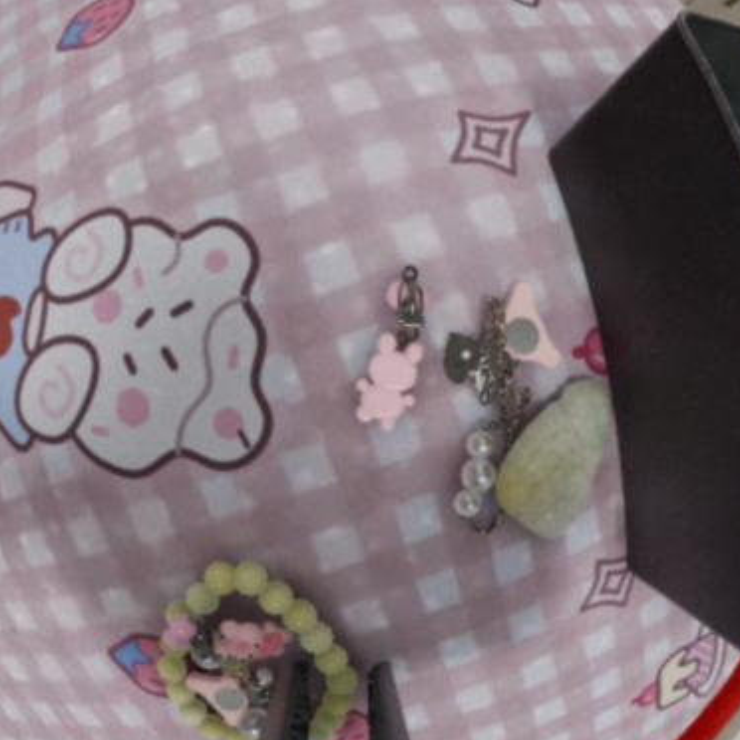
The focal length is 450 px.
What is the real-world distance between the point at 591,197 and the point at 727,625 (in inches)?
4.59

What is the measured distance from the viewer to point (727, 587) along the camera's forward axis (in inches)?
2.90

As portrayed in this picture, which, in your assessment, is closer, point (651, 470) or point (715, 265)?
point (715, 265)

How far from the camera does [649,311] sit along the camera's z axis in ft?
0.310

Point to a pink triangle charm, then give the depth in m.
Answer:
(528, 339), 0.114 m

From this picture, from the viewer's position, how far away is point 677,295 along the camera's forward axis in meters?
0.083

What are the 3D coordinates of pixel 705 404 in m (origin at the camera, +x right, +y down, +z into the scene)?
(0.075, 0.007, 0.080)

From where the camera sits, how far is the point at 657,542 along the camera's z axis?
104mm

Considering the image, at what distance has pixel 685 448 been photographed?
0.089 metres

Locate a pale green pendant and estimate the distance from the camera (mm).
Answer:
[550, 484], 111 mm

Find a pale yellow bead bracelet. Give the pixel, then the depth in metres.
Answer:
(327,655), 0.109 metres

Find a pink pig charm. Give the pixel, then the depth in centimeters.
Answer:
[273, 637], 10.7 centimeters

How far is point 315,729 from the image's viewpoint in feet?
0.360

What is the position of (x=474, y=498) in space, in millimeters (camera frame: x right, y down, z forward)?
(28, 33, 112)

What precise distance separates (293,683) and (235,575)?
35 mm

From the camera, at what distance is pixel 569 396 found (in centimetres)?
11.5

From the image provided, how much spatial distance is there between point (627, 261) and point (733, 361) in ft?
0.128

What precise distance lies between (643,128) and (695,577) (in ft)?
0.361

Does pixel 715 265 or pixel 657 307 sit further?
pixel 657 307

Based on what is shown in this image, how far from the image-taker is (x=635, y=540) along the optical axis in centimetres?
11.6

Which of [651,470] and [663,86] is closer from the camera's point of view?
[663,86]
